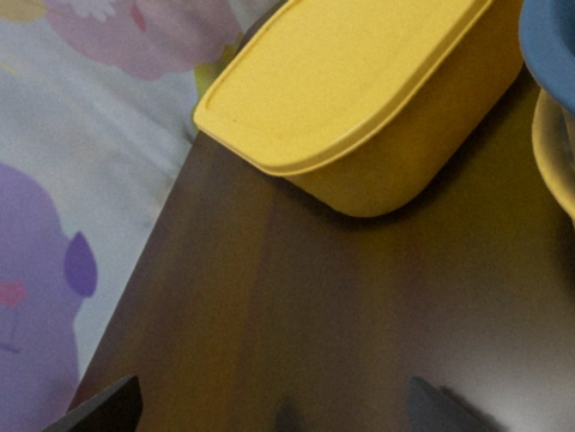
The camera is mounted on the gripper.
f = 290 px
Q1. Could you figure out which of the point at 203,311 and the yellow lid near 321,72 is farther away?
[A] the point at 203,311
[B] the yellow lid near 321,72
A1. [A]

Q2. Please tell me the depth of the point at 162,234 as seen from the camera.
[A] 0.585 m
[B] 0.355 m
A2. [B]

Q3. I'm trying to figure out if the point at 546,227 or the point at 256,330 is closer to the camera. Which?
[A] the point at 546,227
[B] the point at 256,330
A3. [A]

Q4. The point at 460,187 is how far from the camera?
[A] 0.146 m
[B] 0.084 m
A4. [A]

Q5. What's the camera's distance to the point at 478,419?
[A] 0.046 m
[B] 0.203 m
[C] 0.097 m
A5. [C]

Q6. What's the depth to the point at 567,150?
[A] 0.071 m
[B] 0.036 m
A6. [A]

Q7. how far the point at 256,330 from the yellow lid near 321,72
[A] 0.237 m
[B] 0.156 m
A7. [B]

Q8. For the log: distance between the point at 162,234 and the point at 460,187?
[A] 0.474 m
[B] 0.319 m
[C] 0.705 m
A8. [B]

